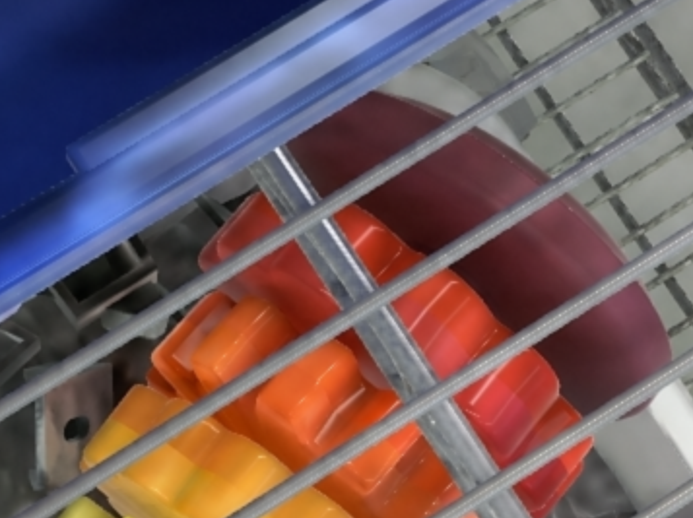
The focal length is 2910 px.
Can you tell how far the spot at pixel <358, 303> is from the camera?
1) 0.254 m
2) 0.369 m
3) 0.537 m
3)
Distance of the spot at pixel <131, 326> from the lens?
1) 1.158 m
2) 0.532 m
2)
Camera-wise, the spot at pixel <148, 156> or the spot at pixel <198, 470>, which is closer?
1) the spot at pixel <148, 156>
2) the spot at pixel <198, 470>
1)
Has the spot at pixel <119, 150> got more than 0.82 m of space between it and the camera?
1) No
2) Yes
1)
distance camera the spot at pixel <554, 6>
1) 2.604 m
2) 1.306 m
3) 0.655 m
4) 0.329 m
2)
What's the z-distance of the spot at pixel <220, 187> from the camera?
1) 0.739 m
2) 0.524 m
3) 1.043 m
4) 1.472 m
3)
